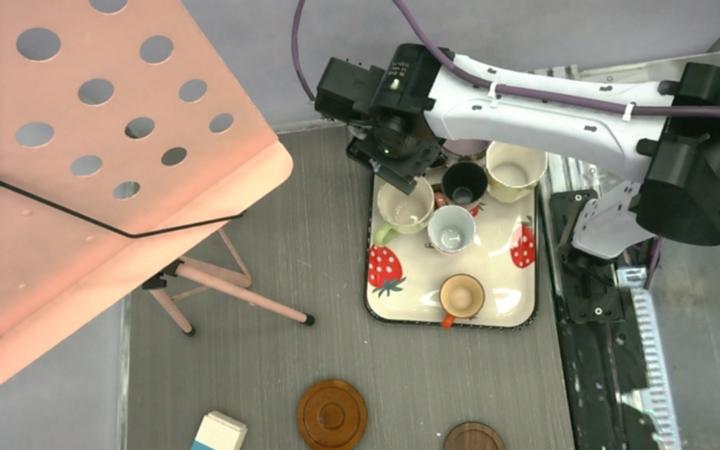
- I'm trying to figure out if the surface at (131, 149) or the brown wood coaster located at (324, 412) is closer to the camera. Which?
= surface at (131, 149)
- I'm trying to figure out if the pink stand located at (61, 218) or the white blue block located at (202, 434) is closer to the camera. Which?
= pink stand
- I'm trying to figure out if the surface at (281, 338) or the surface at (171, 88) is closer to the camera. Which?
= surface at (171, 88)
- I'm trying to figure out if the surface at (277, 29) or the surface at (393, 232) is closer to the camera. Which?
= surface at (277, 29)
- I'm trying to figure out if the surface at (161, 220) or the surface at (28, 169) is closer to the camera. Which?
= surface at (28, 169)
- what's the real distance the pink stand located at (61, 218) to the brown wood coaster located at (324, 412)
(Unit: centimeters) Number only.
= 54.1
